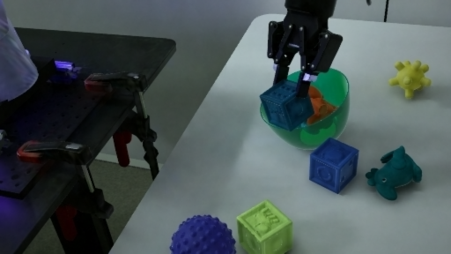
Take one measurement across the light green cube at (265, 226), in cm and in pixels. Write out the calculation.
Real size ≈ 7.4 cm
Opposite edges: (237, 226), (292, 226)
Size in the image = 292 - 237 = 55 px
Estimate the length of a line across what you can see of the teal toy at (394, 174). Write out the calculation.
Real size ≈ 7.0 cm
Opposite edges: (376, 189), (413, 159)
Size in the image = √((413 - 376)² + (189 - 159)²) = 48 px
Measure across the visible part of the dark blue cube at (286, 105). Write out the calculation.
Real size ≈ 7.4 cm
Opposite edges: (272, 86), (301, 124)
Size in the image = √((301 - 272)² + (124 - 86)²) = 48 px
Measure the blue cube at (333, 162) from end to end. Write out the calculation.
Real size ≈ 7.6 cm
Opposite edges: (322, 186), (344, 143)
Size in the image = √((344 - 322)² + (186 - 143)²) = 48 px
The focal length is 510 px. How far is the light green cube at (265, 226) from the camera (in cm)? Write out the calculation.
Distance from the camera = focal length × real size / size in the image = 510 × 7.4 / 55 = 68.6 cm
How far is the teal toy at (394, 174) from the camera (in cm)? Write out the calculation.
Distance from the camera = focal length × real size / size in the image = 510 × 7.0 / 48 = 74.4 cm
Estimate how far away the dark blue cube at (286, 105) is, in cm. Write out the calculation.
Distance from the camera = focal length × real size / size in the image = 510 × 7.4 / 48 = 78.6 cm
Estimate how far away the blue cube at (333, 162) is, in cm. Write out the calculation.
Distance from the camera = focal length × real size / size in the image = 510 × 7.6 / 48 = 80.8 cm
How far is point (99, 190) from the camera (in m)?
0.714
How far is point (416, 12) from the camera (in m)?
1.175
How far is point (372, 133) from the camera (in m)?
0.885
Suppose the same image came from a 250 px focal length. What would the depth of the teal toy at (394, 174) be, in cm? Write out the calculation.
Distance from the camera = focal length × real size / size in the image = 250 × 7.0 / 48 = 36.5 cm
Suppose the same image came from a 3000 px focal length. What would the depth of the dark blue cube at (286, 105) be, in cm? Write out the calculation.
Distance from the camera = focal length × real size / size in the image = 3000 × 7.4 / 48 = 462.5 cm
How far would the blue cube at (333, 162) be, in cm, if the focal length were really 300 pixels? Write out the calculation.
Distance from the camera = focal length × real size / size in the image = 300 × 7.6 / 48 = 47.5 cm
